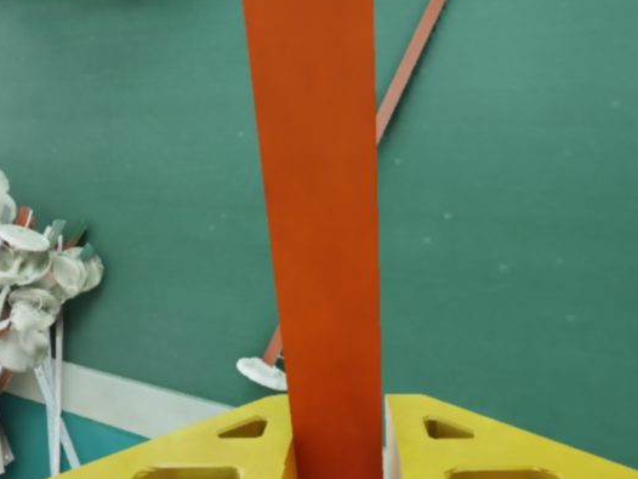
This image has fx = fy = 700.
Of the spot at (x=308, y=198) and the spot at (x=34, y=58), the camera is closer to the spot at (x=308, y=198).
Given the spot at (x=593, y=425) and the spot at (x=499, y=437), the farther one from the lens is the spot at (x=593, y=425).
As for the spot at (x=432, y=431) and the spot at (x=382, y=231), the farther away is the spot at (x=382, y=231).
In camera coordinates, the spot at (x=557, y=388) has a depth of forty centimetres.
